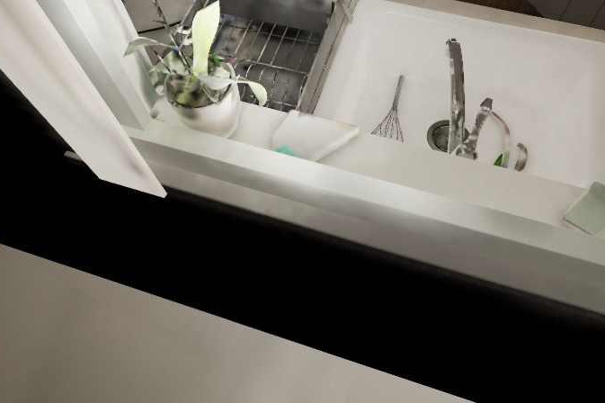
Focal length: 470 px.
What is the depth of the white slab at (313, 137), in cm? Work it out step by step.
Actual span ≈ 9.8 cm
Endpoints: (276, 128), (342, 145)
Apparent span = √((342 - 276)² + (145 - 128)²) = 68 px
Depth = focal length × actual span / apparent span = 470 × 9.8 / 68 = 67.7 cm
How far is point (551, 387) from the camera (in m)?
1.011
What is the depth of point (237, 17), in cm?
115.6
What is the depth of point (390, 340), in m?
1.116
